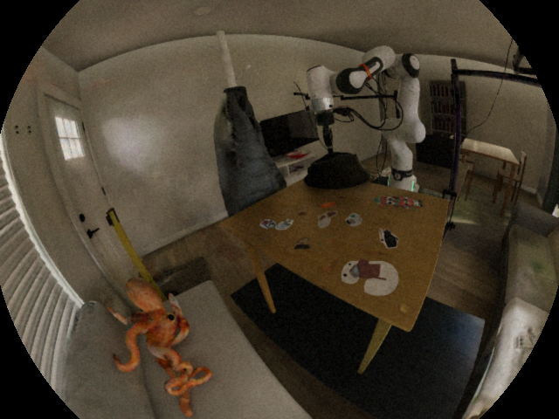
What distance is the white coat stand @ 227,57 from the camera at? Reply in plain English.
I'd estimate 0.749 m.

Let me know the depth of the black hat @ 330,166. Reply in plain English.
Approximately 0.706 m.

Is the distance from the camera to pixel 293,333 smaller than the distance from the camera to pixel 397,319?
No

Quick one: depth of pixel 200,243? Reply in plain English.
It's about 2.266 m away.

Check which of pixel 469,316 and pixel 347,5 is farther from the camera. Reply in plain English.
I think pixel 347,5.

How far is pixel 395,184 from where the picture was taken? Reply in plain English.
Approximately 0.890 m.

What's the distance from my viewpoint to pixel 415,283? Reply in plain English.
Somewhere near 0.292 m.

